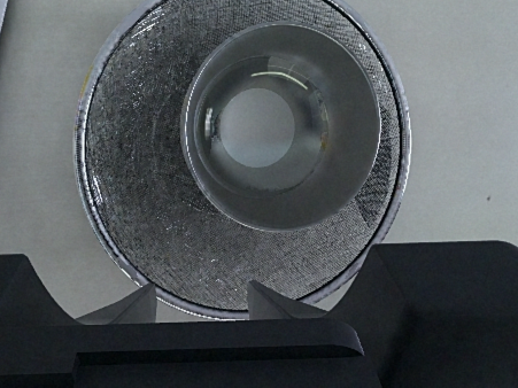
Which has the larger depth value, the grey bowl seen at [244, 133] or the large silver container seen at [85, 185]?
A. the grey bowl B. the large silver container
A
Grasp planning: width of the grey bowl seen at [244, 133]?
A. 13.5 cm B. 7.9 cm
A
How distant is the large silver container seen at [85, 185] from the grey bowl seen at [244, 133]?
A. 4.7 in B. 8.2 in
A
